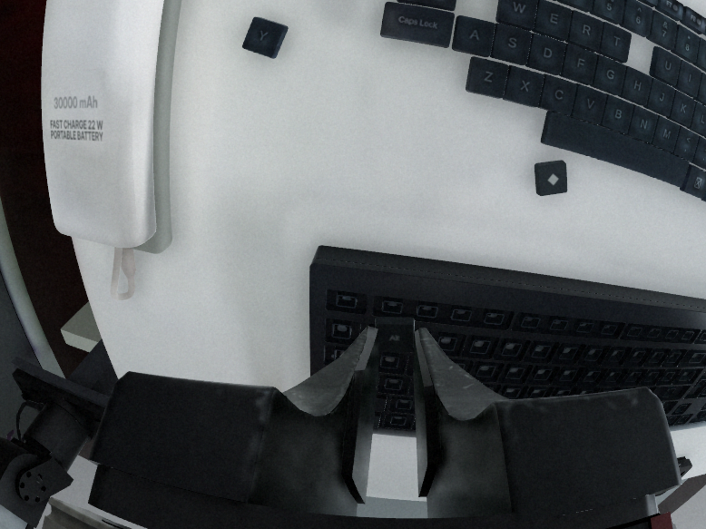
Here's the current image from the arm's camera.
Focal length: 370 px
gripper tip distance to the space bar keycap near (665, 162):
0.16 metres.
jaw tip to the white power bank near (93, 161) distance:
0.16 metres.
